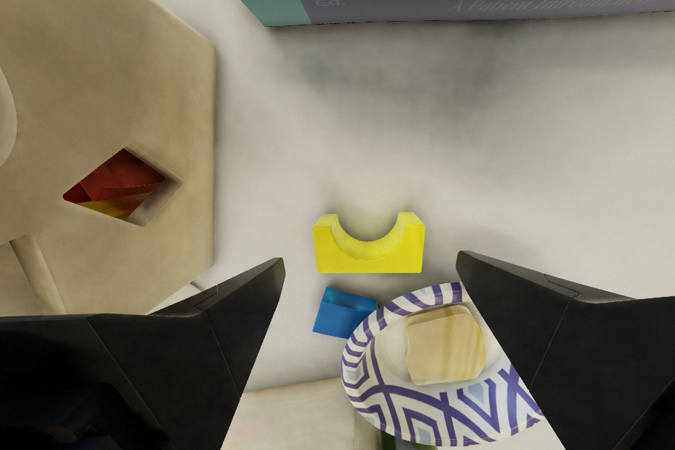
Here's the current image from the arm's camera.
The point at 109,210 is located 13.3 cm from the end effector's fingertips.
For the TCP to aim directly at the yellow arch block at 334,252, the required in-plane correction is 1.9 cm to the left and 0.1 cm up.
From the hand's current position, the tan toy bread slice at 447,329 is to the right.
Counting only the direction the gripper points, the tan toy bread slice at 447,329 is ahead of the jaw tips by 2.3 cm.
The separation between the fingertips and the point at 371,145 measures 7.0 cm.
Aligning the TCP with the point at 569,9 requires a shift to the right.
The fingertips would come level with the yellow arch block at 334,252 after a forward move of 1.2 cm.
